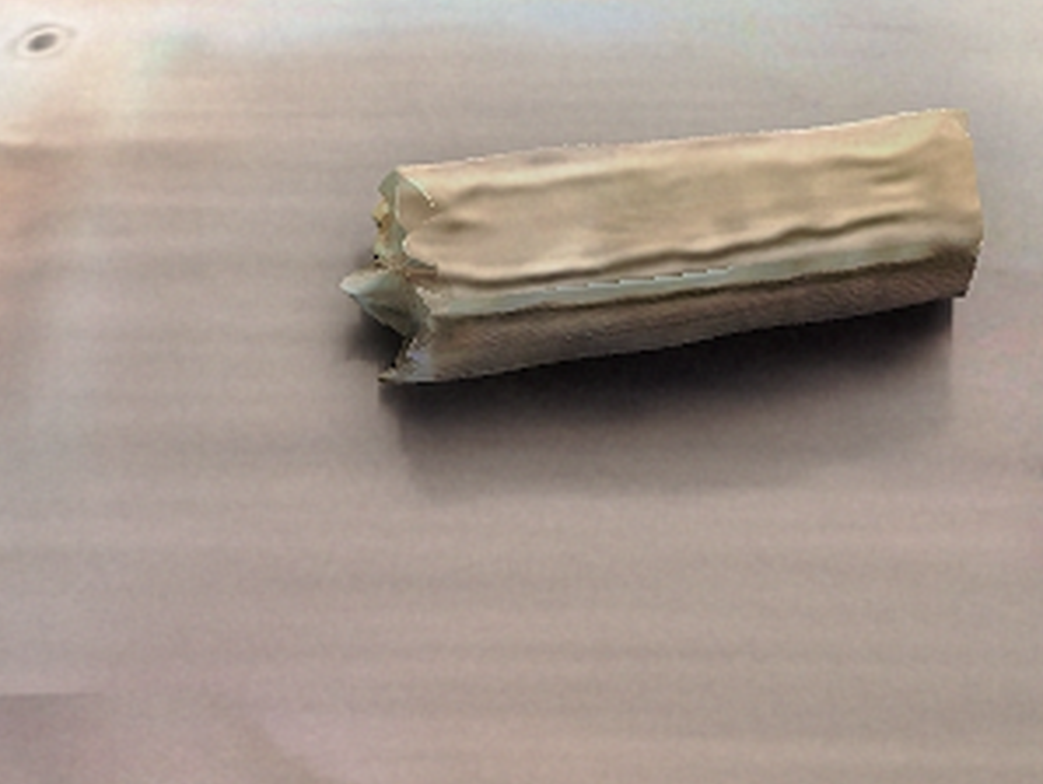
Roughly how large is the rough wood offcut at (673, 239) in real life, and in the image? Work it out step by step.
Real size ≈ 6.1 cm
Edge pixels: (340, 285), (979, 198)
Size in the image = √((979 − 340)² + (285 − 198)²) = 645 px
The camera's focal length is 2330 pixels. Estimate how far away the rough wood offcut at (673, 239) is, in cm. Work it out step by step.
Distance from the camera = focal length × real size ÷ size in the image = 2330 × 6.1 ÷ 645 = 22.0 cm
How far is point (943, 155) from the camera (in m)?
0.225
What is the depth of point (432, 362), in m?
0.220
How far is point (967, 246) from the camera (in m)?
0.217
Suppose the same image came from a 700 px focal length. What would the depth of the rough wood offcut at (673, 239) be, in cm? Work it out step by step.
Distance from the camera = focal length × real size ÷ size in the image = 700 × 6.1 ÷ 645 = 6.6 cm
